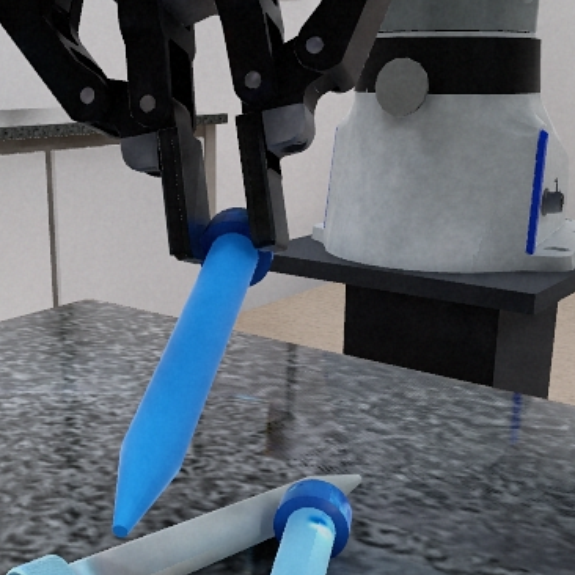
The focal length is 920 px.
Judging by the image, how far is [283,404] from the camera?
38.9 centimetres

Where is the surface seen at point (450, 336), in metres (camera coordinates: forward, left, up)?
(0.617, -0.108, -0.033)

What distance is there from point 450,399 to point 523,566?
137 millimetres

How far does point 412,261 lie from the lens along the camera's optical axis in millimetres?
565

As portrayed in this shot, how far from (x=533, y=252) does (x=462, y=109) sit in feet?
0.322

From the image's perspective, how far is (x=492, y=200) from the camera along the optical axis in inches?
22.18

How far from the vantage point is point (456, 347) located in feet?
2.020

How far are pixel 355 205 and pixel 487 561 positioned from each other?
351mm

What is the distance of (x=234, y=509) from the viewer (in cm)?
26.6

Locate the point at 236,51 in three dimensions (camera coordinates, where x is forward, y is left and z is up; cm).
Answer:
(25.4, 1.4, 6.5)

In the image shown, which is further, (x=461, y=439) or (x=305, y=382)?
(x=305, y=382)

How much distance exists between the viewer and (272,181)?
26.0 centimetres

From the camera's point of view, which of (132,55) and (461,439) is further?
(461,439)

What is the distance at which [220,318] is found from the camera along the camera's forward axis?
0.740ft

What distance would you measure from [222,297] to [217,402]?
0.536 ft

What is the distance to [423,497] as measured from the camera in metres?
0.307

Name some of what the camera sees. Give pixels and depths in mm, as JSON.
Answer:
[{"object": "blue capped tube", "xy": [238, 260], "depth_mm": 251}]
